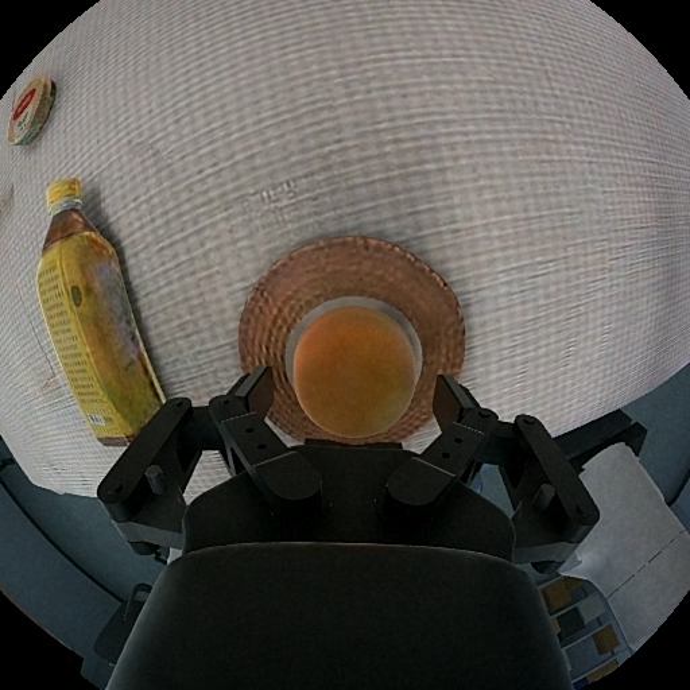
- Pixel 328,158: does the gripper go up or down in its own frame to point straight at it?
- Move the gripper up.
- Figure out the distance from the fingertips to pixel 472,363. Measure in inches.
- About 3.9 inches straight-line.
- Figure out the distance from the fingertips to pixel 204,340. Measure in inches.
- About 4.6 inches straight-line.
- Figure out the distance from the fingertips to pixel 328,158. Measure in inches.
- About 5.3 inches straight-line.
